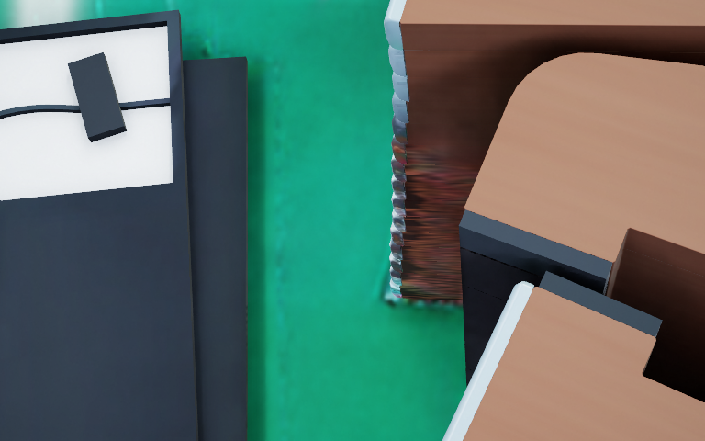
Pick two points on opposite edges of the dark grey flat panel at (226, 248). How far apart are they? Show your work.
True size ≈ 2.3 cm
Opposite edges: (190, 248), (247, 248)
Apparent size = 247 − 190 = 57 px
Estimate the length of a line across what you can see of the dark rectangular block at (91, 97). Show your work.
True size ≈ 1.6 cm
Opposite edges: (78, 102), (116, 91)
Apparent size = √((116 − 78)² + (102 − 91)²) = 40 px
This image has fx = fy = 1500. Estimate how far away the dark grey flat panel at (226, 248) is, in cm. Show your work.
Depth = focal length × true size ÷ apparent size = 1500 × 2.3 ÷ 57 = 60.5 cm
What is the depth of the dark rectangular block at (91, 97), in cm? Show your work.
Depth = focal length × true size ÷ apparent size = 1500 × 1.6 ÷ 40 = 60.0 cm
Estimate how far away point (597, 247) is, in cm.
34.4
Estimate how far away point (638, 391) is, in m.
0.332
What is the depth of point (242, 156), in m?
0.594
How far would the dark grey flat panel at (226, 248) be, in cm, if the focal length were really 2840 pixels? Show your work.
Depth = focal length × true size ÷ apparent size = 2840 × 2.3 ÷ 57 = 114.6 cm
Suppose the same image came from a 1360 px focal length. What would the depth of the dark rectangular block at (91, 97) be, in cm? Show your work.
Depth = focal length × true size ÷ apparent size = 1360 × 1.6 ÷ 40 = 54.4 cm
